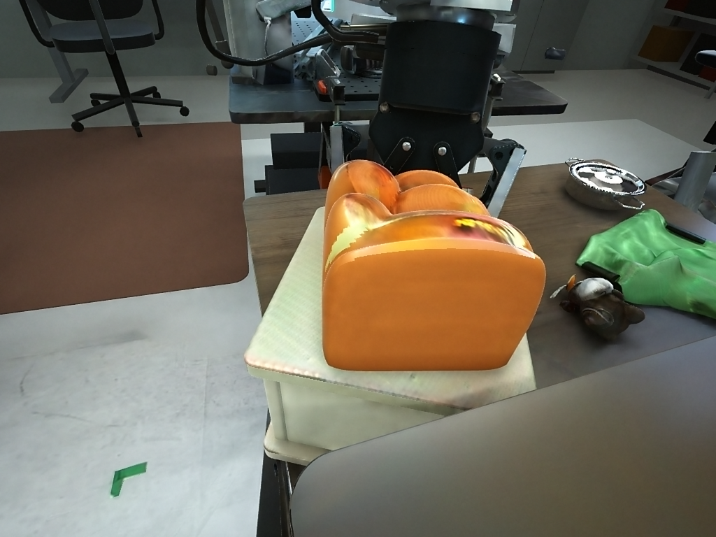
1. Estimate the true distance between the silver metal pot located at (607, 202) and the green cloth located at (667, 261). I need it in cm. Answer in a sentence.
The distance separating the silver metal pot located at (607, 202) and the green cloth located at (667, 261) is roughly 16.4 cm.
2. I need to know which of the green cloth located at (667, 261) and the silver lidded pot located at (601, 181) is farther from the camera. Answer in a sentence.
Comparing the green cloth located at (667, 261) with the silver lidded pot located at (601, 181), the object at greater depth is the silver lidded pot.
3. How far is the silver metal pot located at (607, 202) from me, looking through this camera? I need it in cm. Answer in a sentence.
The depth of the silver metal pot located at (607, 202) is 51.5 cm.
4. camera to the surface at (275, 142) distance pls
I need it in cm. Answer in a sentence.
From the look of it, the surface at (275, 142) is 152.8 cm from the camera.
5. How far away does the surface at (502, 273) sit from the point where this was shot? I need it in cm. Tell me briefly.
The depth of the surface at (502, 273) is 14.6 cm.
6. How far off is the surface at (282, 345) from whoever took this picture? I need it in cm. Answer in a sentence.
The surface at (282, 345) appears at a camera distance of 19.1 cm.
